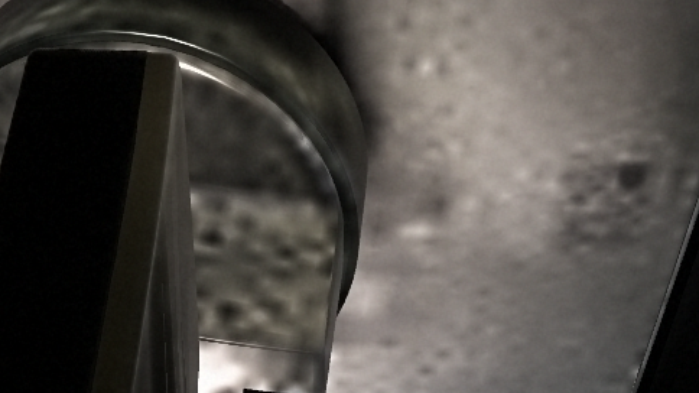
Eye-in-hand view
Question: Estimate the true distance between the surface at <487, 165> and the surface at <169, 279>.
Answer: Around 0.13 m.

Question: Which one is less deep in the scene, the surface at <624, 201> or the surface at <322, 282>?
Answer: The surface at <322, 282>.

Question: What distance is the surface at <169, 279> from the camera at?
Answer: Around 0.07 m.

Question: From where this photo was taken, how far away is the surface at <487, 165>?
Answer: Around 0.20 m.

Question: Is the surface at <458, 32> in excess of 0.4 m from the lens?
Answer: No.

